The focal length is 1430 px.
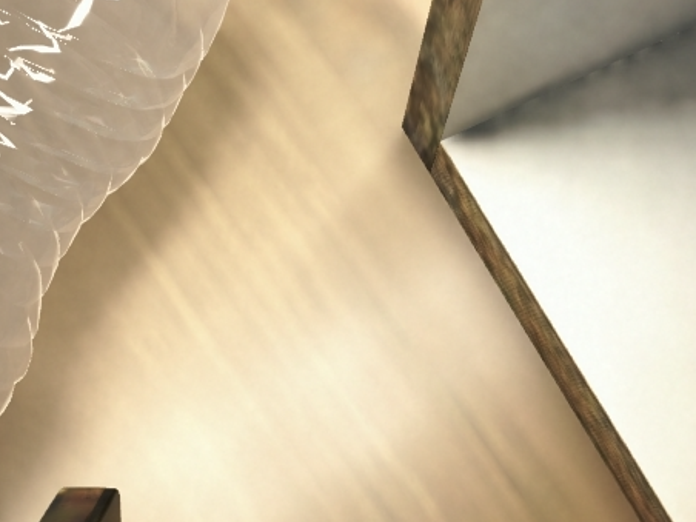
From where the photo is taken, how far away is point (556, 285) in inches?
11.02

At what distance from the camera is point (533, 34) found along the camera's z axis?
0.264 m

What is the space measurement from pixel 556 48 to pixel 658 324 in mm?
58

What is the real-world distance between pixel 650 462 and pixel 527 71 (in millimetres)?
80

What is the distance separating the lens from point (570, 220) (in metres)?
0.285

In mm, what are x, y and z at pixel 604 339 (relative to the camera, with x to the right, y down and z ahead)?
(50, 15, 276)

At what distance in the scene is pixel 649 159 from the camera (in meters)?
0.292

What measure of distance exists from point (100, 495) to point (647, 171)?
155 mm

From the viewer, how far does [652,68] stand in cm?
30.0

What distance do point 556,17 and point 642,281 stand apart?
5.6 cm

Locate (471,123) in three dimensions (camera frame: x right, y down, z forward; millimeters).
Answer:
(25, -28, 290)

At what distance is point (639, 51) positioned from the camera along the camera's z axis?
0.988 ft

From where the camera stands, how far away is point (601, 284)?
281mm

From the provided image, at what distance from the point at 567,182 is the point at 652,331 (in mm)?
35

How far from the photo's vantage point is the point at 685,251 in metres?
0.285

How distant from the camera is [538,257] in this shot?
0.282 meters

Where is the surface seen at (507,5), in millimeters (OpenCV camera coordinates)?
(28, -45, 247)
